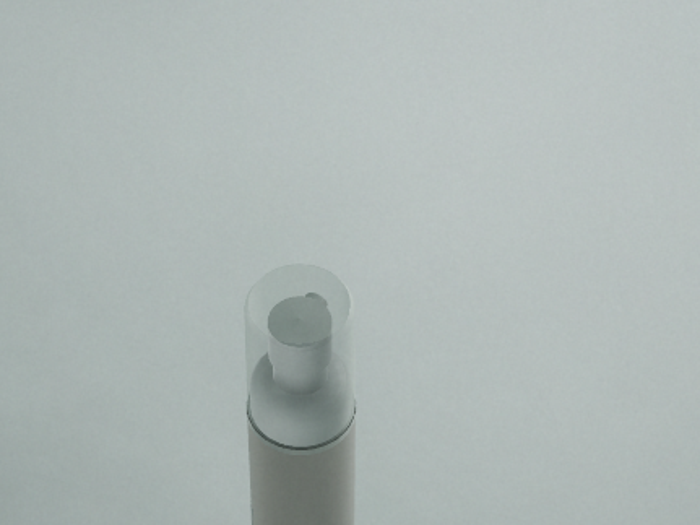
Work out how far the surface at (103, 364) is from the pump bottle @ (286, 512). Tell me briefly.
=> The distance separating the surface at (103, 364) and the pump bottle @ (286, 512) is roughly 12.1 cm.
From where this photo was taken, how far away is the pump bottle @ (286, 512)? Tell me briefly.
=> The pump bottle @ (286, 512) has a depth from the camera of 73.6 cm.
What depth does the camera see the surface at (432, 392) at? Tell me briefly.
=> In this image, the depth of the surface at (432, 392) is roughly 82.9 cm.
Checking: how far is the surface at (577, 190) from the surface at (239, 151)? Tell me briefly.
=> The real-world distance between the surface at (577, 190) and the surface at (239, 151) is approximately 11.2 cm.
